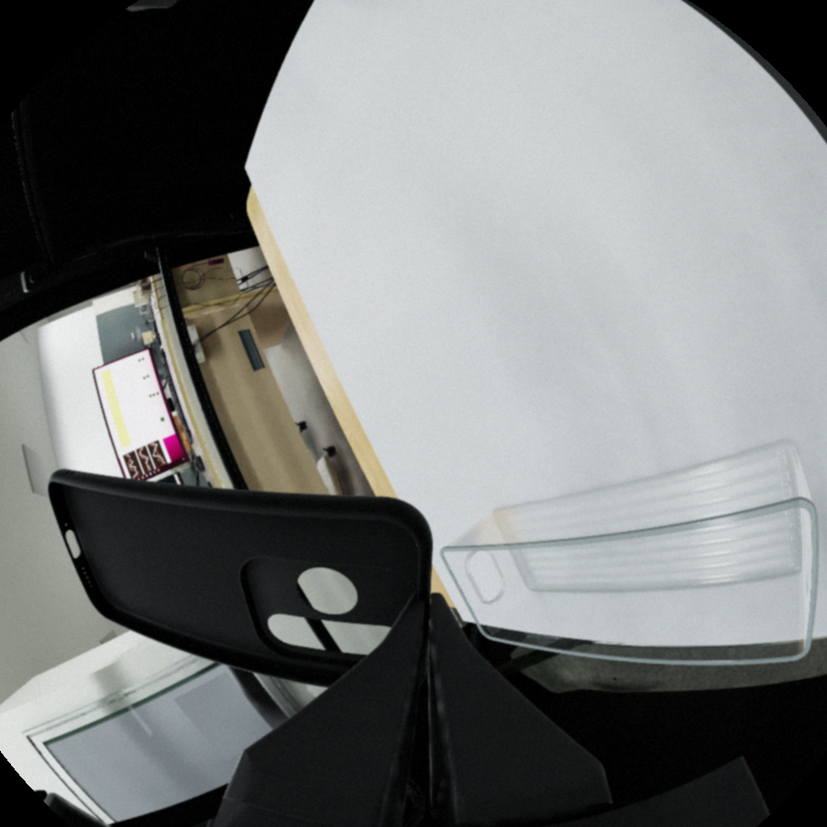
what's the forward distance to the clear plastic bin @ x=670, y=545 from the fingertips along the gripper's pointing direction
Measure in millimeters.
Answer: 88 mm.
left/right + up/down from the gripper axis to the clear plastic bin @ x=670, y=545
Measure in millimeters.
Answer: Right: 166 mm; down: 47 mm.
